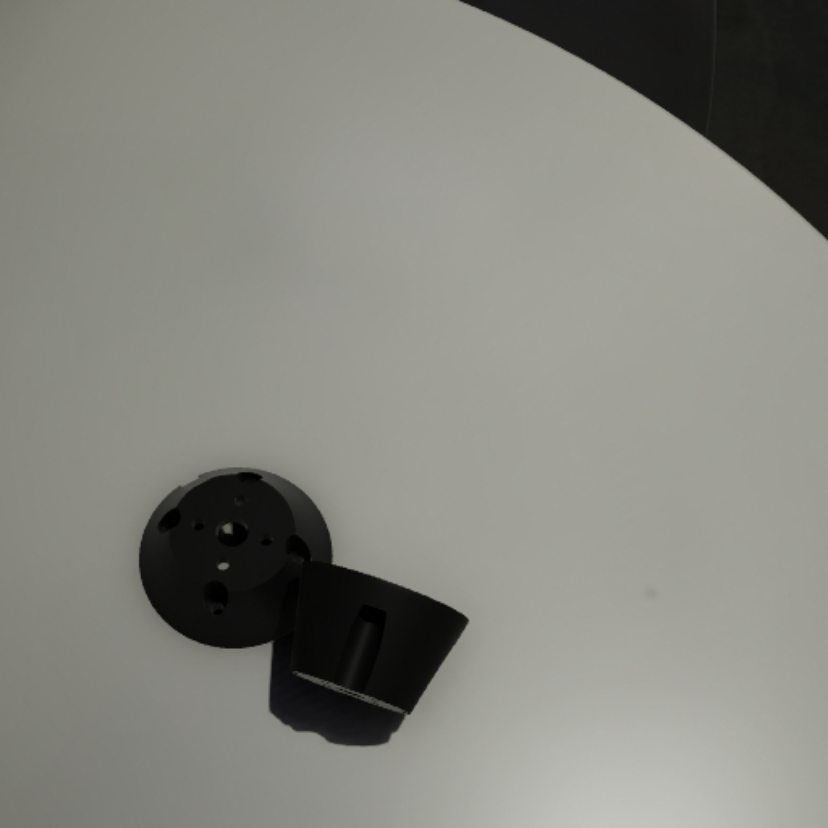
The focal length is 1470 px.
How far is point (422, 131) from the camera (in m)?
0.648
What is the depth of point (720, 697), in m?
0.541
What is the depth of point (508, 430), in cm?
58.6
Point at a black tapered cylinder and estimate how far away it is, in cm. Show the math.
Pixel: (350, 621)
Edges: (296, 611), (441, 664)
Size in the image = sqrt((441 - 296)**2 + (664 - 611)**2) = 154 px
Actual size ~ 5.4 cm
Distance = focal length * actual size / size in the image = 1470 * 5.4 / 154 = 51.5 cm
